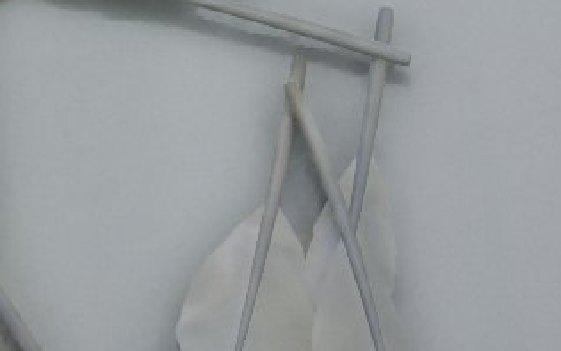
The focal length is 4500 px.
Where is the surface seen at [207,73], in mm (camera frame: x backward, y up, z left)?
(-837, 19, 14)

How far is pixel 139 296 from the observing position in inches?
31.91

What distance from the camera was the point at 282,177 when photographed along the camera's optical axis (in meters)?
0.821

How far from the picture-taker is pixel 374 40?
83.9 cm

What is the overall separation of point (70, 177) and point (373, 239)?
0.057m

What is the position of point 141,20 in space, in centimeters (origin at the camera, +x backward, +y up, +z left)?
(-84.3, 2.9, 2.6)

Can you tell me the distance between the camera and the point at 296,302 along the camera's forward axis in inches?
31.78

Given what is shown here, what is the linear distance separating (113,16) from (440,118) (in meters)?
0.065

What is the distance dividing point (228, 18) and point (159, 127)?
28 millimetres

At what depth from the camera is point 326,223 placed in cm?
81.6

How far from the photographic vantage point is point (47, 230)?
0.817 meters

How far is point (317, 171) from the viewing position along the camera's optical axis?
820mm

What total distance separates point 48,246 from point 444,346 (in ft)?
0.242

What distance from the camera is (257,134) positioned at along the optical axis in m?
0.830

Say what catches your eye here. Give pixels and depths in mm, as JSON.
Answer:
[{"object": "white feather", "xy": [364, 310], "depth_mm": 805}]
